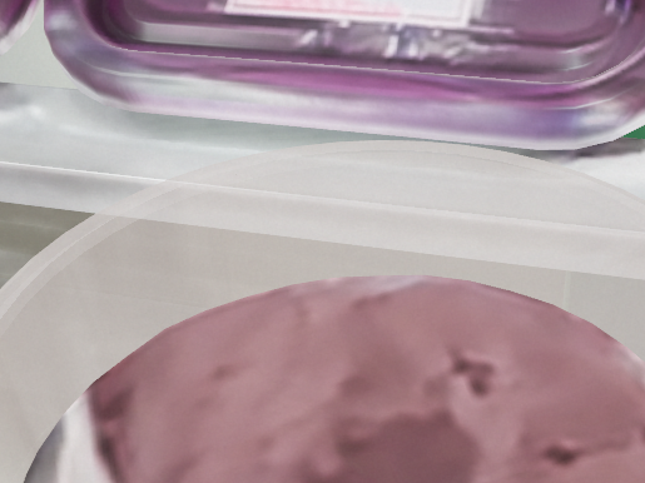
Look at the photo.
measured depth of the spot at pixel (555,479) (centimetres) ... 11.2
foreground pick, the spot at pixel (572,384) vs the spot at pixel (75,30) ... spot at pixel (572,384)
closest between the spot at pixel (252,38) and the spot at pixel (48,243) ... spot at pixel (252,38)
